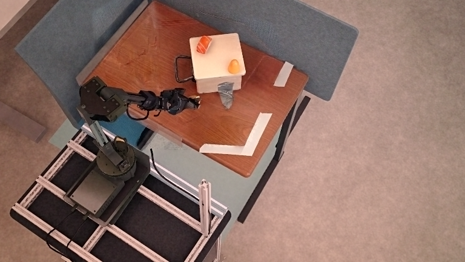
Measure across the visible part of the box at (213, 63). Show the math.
True size ≈ 14.8 cm
Edge pixels: (193, 66), (243, 60)
Size in pixels = √((243 − 193)² + (66 − 60)²) = 50 px
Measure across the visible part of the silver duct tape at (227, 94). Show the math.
True size ≈ 8.1 cm
Edge pixels: (226, 82), (226, 109)
Size in pixels = 109 − 82 = 27 px
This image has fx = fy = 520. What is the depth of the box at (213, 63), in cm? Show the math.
Distance from the camera = focal length × true size / size in pixels = 520 × 14.8 / 50 = 153.9 cm
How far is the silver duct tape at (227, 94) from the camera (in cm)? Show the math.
Distance from the camera = focal length × true size / size in pixels = 520 × 8.1 / 27 = 156.0 cm
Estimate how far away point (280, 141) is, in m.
2.01
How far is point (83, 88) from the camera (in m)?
1.12
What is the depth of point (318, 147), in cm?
224.7
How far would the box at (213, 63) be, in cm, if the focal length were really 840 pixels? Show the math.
Distance from the camera = focal length × true size / size in pixels = 840 × 14.8 / 50 = 248.6 cm
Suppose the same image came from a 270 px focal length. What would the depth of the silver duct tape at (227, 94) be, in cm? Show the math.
Distance from the camera = focal length × true size / size in pixels = 270 × 8.1 / 27 = 81.0 cm
